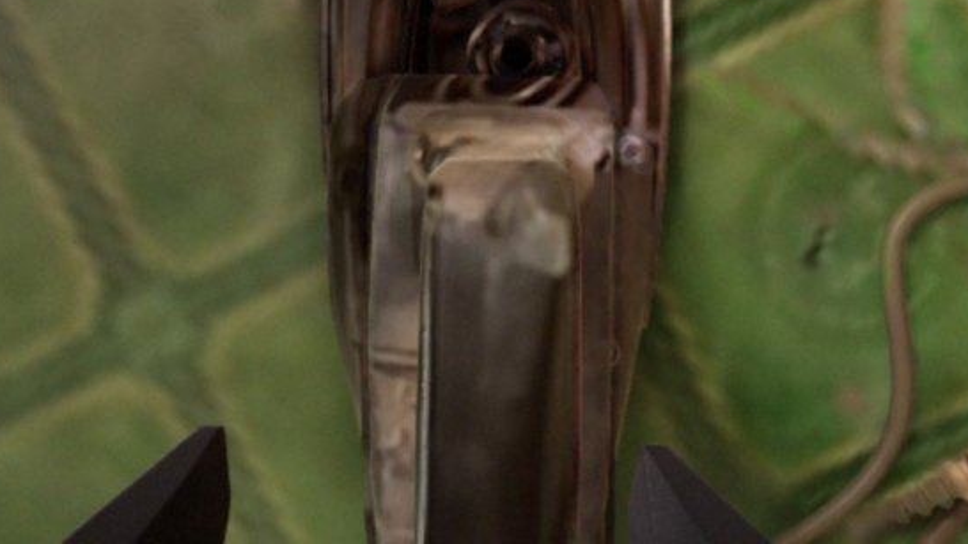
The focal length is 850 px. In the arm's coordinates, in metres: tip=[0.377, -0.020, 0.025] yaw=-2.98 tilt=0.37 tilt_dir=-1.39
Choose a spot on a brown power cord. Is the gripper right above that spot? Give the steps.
Brown power cord: at (866, 477)
Where the gripper would land: (434, 380)
Gap right in the image: about 0.138 m
Gap up in the image: about -0.063 m
Image right, in the arm's axes = (cos(yaw), sin(yaw)) = (cos(-2.98), sin(-2.98)) = (-0.987, -0.161)
Image up, in the arm's axes = (-sin(yaw), cos(yaw)) = (0.161, -0.987)
Move = gap right * image right + gap up * image up = 0.138 * (-0.987, -0.161) + (-0.063) * (0.161, -0.987) = (-0.146, 0.040) m
Goal = tip + move = (0.377, -0.020) + (-0.146, 0.040) = (0.231, 0.020) m
Length of the move = sqrt((-0.146)^2 + 0.040^2) = 0.151 m
Lined up (within 0.02 m)? 0.151 >= 0.02, so no
